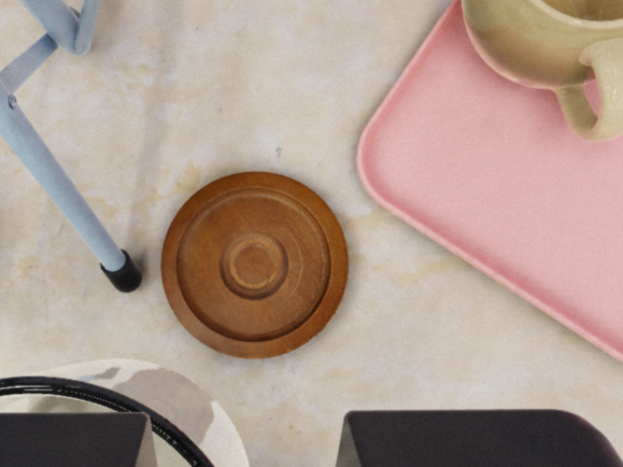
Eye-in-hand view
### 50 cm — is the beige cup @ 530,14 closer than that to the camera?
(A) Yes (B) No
A

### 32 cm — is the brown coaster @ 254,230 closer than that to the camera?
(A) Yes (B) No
B

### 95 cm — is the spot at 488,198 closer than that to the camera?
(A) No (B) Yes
B

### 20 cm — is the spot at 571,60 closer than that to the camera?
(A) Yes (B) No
B

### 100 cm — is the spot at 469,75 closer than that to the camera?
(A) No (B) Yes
B

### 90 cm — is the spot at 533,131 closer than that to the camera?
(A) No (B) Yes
B

